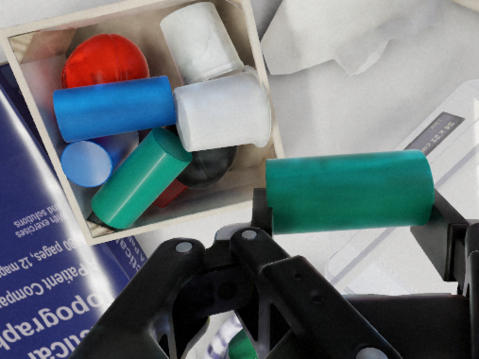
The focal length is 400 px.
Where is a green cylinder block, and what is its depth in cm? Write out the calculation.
Position in the image: (366, 197)
Edge pixels: (266, 197), (433, 186)
Span in pixels = sqrt((433 - 266)^2 + (197 - 186)^2) = 167 px
Physical span ≈ 6.0 cm
Distance = focal length * physical span / span in pixels = 400 * 6.0 / 167 = 14.4 cm
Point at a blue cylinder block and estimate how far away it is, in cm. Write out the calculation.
Position in the image: (72, 106)
Edge pixels: (110, 83), (118, 133)
Span in pixels = sqrt((118 - 110)^2 + (133 - 83)^2) = 51 px
Physical span ≈ 2.8 cm
Distance = focal length * physical span / span in pixels = 400 * 2.8 / 51 = 22.0 cm
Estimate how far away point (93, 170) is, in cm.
23.4
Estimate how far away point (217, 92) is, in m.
0.222
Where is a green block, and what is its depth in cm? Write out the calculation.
Position in the image: (142, 191)
Edge pixels: (122, 163), (158, 196)
Span in pixels = sqrt((158 - 122)^2 + (196 - 163)^2) = 49 px
Physical span ≈ 2.8 cm
Distance = focal length * physical span / span in pixels = 400 * 2.8 / 49 = 22.9 cm
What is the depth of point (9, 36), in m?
0.209
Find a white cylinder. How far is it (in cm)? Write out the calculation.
Position in the image: (221, 113)
Edge pixels: (219, 78), (226, 146)
Span in pixels = sqrt((226 - 219)^2 + (146 - 78)^2) = 68 px
Physical span ≈ 3.9 cm
Distance = focal length * physical span / span in pixels = 400 * 3.9 / 68 = 22.9 cm
